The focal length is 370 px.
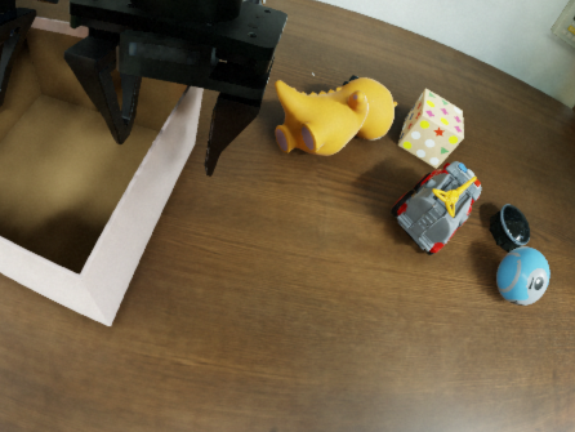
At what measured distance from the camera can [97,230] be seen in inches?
10.30

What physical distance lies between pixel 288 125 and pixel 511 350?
32.7cm

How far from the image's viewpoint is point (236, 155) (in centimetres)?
34.1

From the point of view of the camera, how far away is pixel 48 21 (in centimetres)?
22.9

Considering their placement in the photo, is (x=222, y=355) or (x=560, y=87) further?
(x=560, y=87)

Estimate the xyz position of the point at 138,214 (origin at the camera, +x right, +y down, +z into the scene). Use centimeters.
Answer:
(-9.1, 0.0, 21.4)

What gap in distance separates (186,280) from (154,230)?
0.163ft

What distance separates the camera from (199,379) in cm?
23.5

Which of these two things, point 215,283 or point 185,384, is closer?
point 185,384

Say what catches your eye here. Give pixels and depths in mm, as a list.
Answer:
- cream patterned cube (433,117): 370 mm
- blue ball (529,267): 307 mm

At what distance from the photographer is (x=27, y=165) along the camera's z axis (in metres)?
0.27

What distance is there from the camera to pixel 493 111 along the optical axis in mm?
544

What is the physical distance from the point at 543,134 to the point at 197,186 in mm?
637

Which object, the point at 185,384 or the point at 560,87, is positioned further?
the point at 560,87

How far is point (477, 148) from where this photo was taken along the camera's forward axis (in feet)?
1.54

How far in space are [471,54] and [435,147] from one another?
40.6cm

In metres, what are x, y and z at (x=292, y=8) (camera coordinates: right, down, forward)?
(0.015, -0.331, 0.525)

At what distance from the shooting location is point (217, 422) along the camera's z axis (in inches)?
8.82
